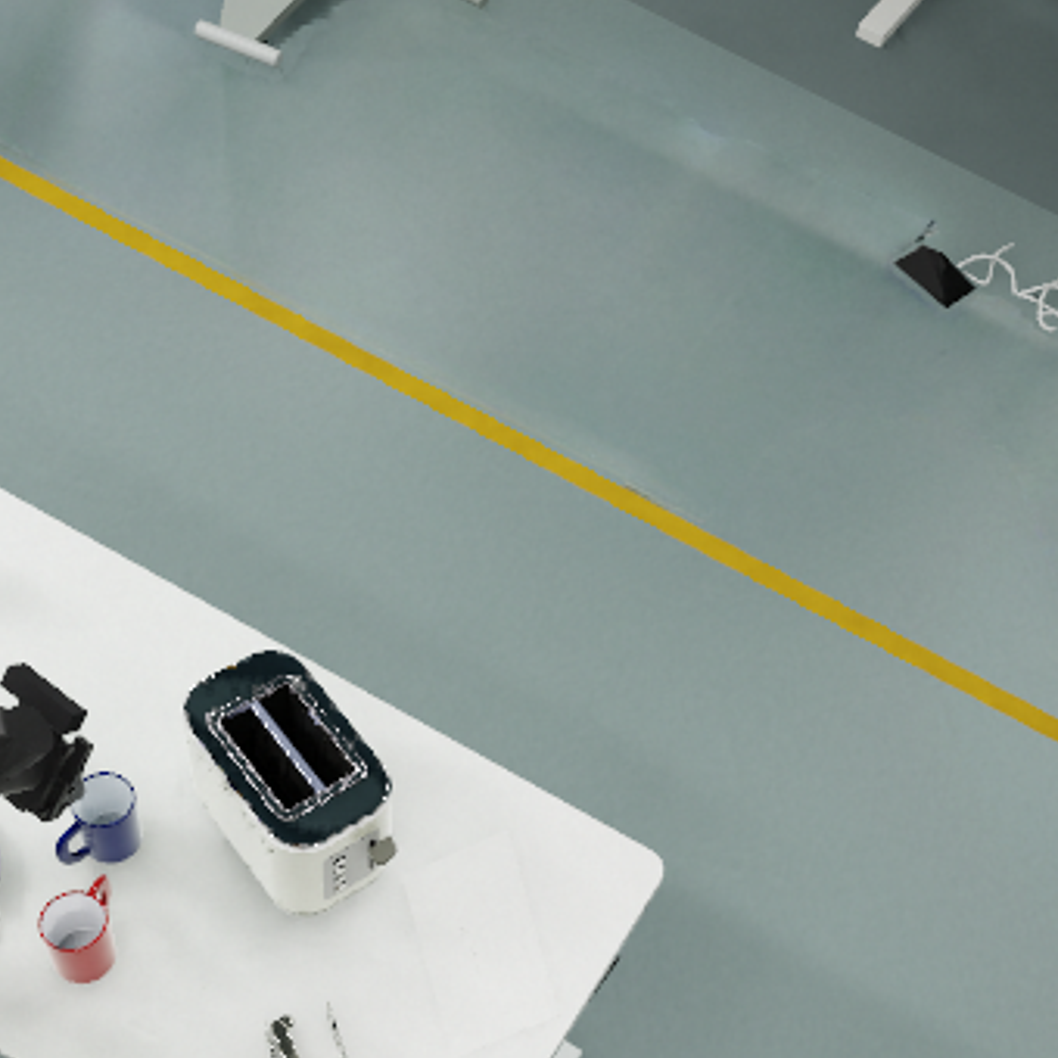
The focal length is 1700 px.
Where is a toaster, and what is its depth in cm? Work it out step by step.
Location: (250, 782)
Opposite edges: (212, 675), (368, 886)
Span in the image = √((368 - 212)² + (886 - 675)²) = 262 px
Physical span ≈ 29.7 cm
Distance from the camera = focal length × physical span / span in the image = 1700 × 29.7 / 262 = 192.7 cm
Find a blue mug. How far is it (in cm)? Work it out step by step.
Location: (119, 835)
Opposite edges: (99, 772), (99, 861)
Span in the image = 861 - 772 = 89 px
Physical span ≈ 10.3 cm
Distance from the camera = focal length × physical span / span in the image = 1700 × 10.3 / 89 = 196.7 cm
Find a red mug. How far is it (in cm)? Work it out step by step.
Location: (79, 928)
Opposite edges: (73, 890), (79, 983)
Span in the image = √((79 - 73)² + (983 - 890)²) = 93 px
Physical span ≈ 10.4 cm
Distance from the camera = focal length × physical span / span in the image = 1700 × 10.4 / 93 = 190.1 cm
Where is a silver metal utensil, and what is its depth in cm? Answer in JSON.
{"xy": [284, 1022], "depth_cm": 188.5}
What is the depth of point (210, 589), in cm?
314.2
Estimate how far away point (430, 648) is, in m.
3.14
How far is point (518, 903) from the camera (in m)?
2.02
